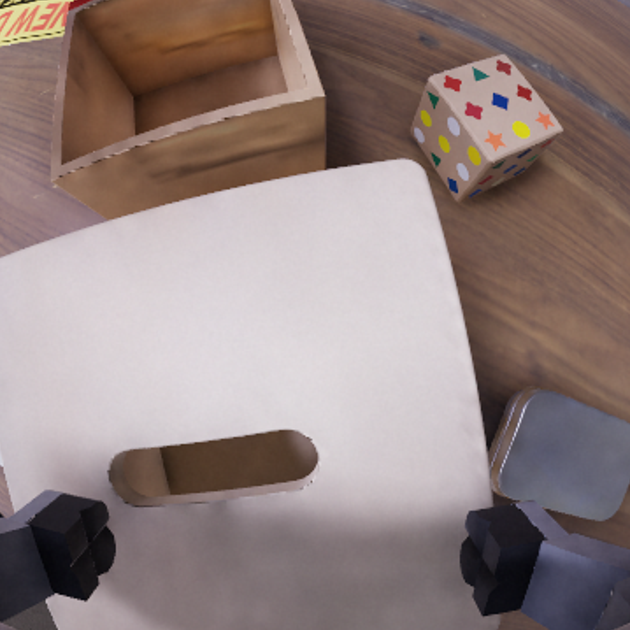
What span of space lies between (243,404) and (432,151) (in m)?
0.182

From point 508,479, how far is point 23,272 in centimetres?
22.7

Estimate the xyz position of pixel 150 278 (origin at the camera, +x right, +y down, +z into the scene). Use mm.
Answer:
(-45, -10, 105)

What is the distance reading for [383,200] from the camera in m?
0.106

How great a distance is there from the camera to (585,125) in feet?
0.743

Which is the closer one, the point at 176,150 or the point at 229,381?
the point at 229,381

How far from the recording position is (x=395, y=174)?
0.107 meters

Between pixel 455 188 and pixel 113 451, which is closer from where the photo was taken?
pixel 113 451

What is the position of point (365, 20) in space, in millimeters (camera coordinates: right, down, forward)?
(36, -212, 238)

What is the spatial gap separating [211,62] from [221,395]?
0.735 feet

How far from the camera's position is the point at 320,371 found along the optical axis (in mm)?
101

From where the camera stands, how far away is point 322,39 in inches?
9.31

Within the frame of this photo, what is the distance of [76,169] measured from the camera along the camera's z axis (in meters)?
0.134

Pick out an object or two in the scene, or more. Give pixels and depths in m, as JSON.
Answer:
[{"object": "light brown cube", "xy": [490, 102], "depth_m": 0.169}]

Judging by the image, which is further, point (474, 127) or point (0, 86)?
point (0, 86)

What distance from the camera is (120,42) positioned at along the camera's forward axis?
0.180 metres

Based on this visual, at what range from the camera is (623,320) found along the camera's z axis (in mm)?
211

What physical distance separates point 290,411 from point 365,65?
0.768 feet
